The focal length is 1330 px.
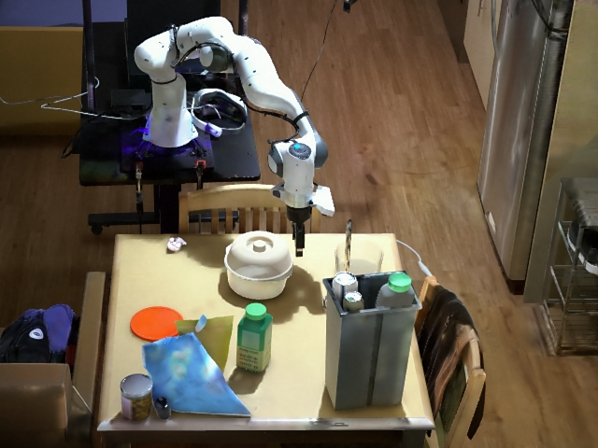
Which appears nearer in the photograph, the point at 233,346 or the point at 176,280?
the point at 233,346

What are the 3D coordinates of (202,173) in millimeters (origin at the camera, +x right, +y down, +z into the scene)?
(-322, -169, 4427)

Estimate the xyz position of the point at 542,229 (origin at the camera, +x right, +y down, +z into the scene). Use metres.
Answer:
(0.943, 0.020, 5.155)

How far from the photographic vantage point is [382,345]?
353.0 centimetres

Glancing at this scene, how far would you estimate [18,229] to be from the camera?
5642mm

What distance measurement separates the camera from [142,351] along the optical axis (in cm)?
364.4

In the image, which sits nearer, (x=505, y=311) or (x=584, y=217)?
(x=584, y=217)

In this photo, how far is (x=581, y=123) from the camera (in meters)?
4.899

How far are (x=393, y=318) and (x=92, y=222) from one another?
7.772 ft

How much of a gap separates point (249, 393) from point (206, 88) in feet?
5.049

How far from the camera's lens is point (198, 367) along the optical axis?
11.711ft

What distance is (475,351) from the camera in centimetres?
370.8

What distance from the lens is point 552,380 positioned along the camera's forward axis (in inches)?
195.70

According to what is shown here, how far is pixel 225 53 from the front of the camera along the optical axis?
4004 millimetres

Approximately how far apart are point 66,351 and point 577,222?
6.215 feet

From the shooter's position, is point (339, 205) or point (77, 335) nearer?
point (77, 335)

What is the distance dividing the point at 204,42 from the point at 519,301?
2000mm
